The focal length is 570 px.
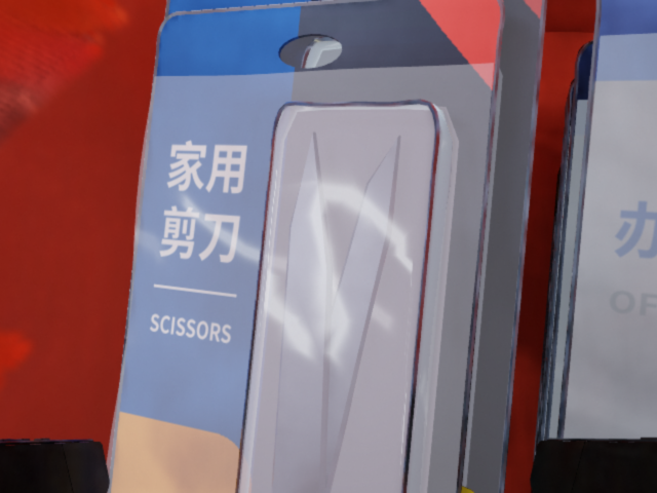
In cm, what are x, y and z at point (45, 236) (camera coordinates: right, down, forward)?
(-8.7, -0.3, 17.1)

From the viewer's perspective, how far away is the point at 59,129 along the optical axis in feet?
0.563

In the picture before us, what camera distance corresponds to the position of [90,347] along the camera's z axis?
19.1cm

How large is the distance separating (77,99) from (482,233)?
0.443 feet

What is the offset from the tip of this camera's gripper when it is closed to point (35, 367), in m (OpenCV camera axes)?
(-0.089, 0.001, 0.060)

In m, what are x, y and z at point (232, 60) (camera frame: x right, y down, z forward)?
(-0.022, -0.043, 0.131)

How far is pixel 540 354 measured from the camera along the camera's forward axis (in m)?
0.263

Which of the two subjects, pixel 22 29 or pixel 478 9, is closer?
pixel 478 9

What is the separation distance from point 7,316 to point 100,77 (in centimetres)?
8.1

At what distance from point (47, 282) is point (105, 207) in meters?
0.032

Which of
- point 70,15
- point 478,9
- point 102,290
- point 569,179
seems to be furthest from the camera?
point 102,290

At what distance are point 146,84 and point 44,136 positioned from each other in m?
0.048

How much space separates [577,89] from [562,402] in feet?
0.266

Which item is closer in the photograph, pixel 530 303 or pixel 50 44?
pixel 50 44

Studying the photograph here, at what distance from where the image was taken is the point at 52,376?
0.585 ft

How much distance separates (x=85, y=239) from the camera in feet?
0.605

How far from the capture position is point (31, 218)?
16.6 centimetres

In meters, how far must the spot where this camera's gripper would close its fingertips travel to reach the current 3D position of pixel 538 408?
0.182

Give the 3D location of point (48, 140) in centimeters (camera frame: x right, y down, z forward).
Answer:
(-8.5, -3.2, 16.9)

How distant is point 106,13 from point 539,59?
0.138 meters

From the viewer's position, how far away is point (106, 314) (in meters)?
0.196

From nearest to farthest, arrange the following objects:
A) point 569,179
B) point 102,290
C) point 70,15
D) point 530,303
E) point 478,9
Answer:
point 478,9 → point 569,179 → point 70,15 → point 102,290 → point 530,303

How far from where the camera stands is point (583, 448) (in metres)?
0.096

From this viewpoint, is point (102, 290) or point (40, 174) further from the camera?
point (102, 290)

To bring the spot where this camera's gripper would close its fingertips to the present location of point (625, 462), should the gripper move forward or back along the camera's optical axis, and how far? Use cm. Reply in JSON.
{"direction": "back", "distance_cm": 2.7}

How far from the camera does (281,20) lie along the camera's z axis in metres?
0.128

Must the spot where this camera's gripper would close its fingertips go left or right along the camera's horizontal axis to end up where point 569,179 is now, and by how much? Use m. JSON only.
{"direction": "right", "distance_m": 0.065}
